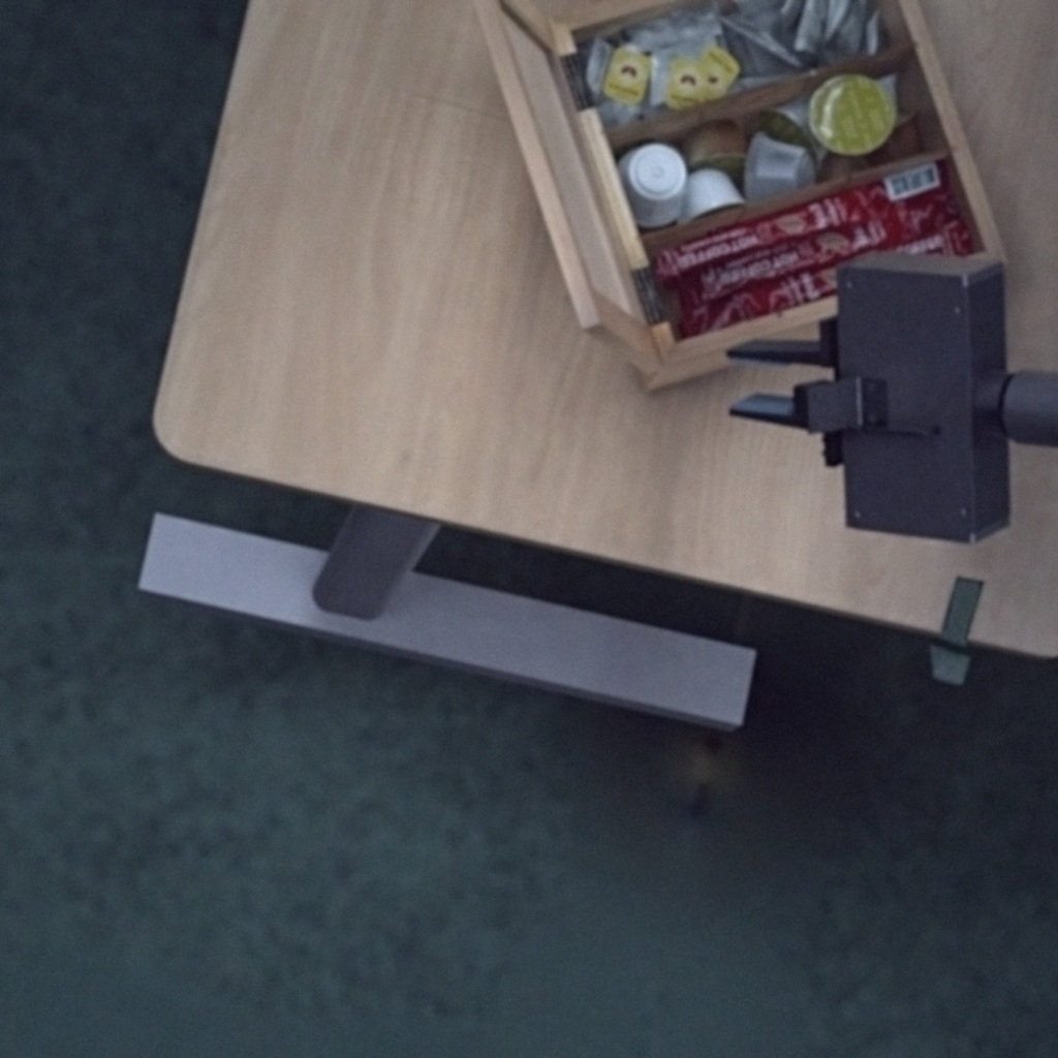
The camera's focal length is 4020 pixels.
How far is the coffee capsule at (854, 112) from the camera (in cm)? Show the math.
Real size ≈ 5.3 cm
Endpoints: (818, 139), (884, 90)
Apparent size = √((884 - 818)² + (139 - 90)²) = 82 px
Distance from the camera = focal length · real size / apparent size = 4020 · 5.3 / 82 = 259.8 cm
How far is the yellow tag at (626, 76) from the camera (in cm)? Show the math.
Real size ≈ 3.2 cm
Endpoints: (620, 101), (634, 52)
Apparent size = √((634 - 620)² + (101 - 52)²) = 51 px
Distance from the camera = focal length · real size / apparent size = 4020 · 3.2 / 51 = 252.2 cm
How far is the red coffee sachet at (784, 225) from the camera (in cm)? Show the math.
Real size ≈ 14.1 cm
Endpoints: (658, 259), (872, 202)
Apparent size = √((872 - 658)² + (259 - 202)²) = 221 px
Distance from the camera = focal length · real size / apparent size = 4020 · 14.1 / 221 = 256.5 cm
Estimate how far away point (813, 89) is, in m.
2.534
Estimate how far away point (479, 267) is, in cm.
252.3
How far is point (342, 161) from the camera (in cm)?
252.3
